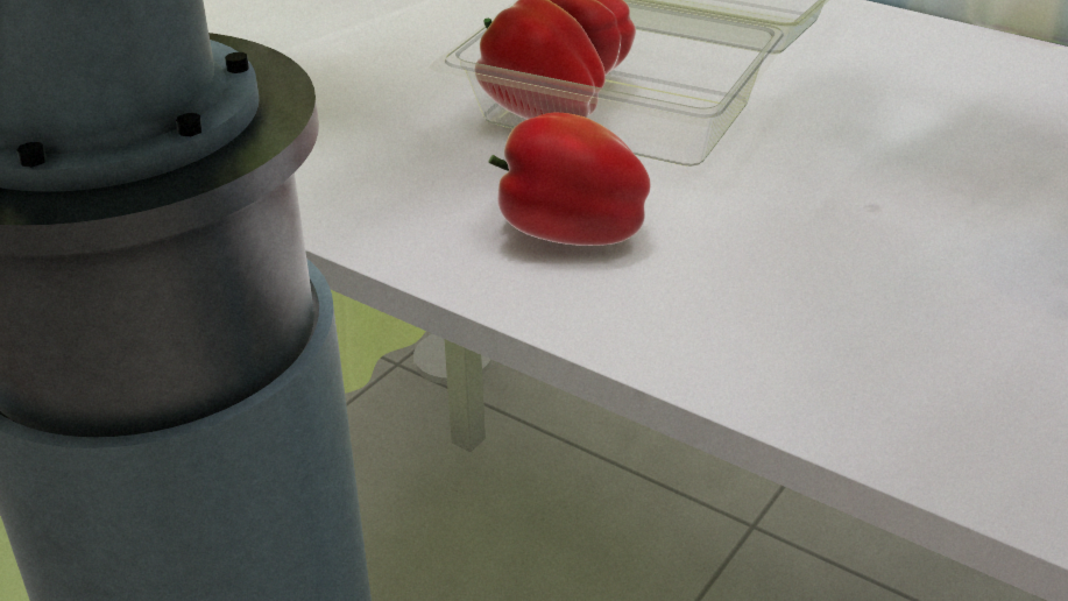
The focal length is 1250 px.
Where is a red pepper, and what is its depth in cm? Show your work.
Pixel: (608, 184)
Edge pixels: (489, 163), (648, 194)
Apparent size = √((648 − 489)² + (194 − 163)²) = 162 px
Actual size ≈ 10.5 cm
Distance from the camera = focal length × actual size / apparent size = 1250 × 10.5 / 162 = 81.0 cm
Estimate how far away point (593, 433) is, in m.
1.762
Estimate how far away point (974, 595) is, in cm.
152.0
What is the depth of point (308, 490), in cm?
61.6
